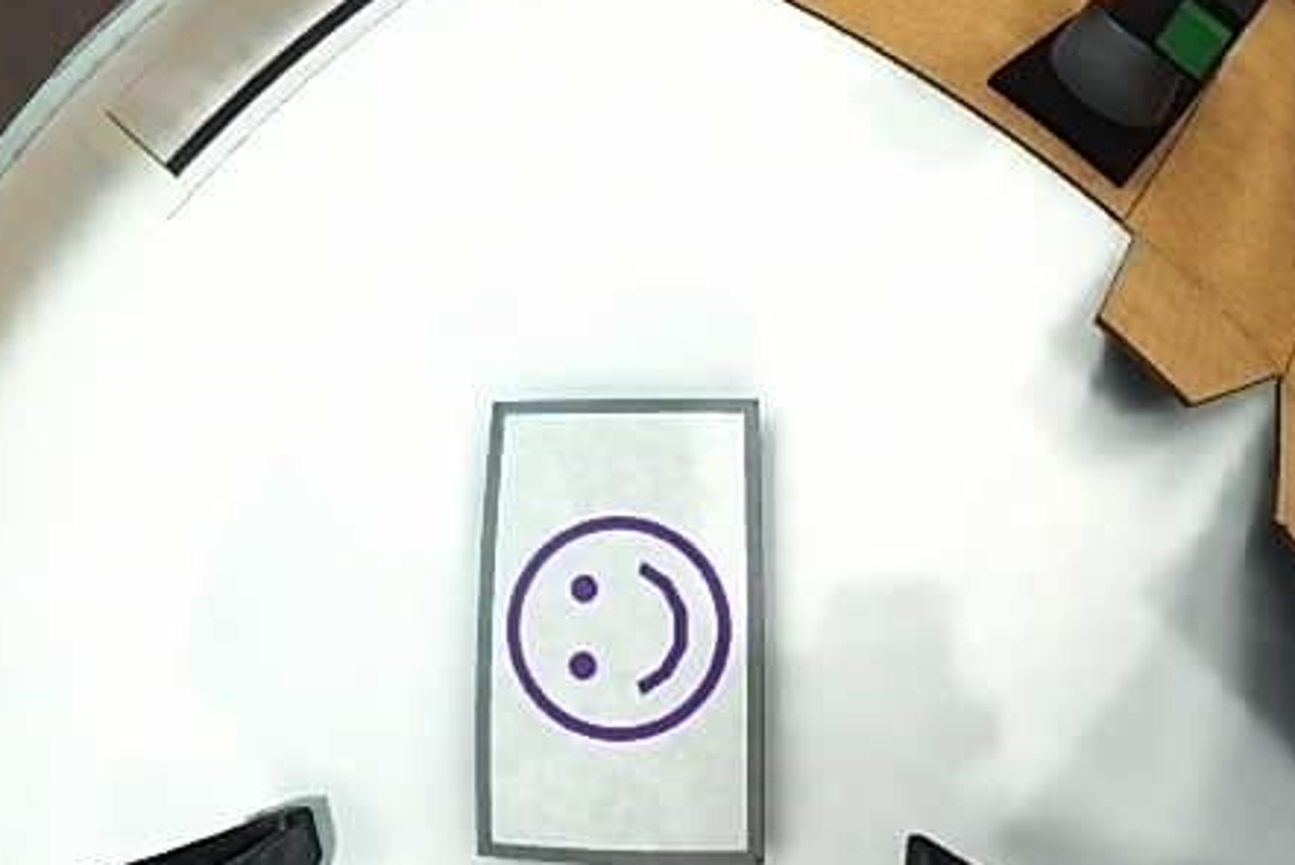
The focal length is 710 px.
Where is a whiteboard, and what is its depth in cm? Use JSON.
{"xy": [646, 540], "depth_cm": 14.8}
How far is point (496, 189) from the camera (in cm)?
17.9
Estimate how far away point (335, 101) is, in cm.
19.0
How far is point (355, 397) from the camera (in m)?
0.164
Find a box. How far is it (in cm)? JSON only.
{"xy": [1258, 192], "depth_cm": 18.4}
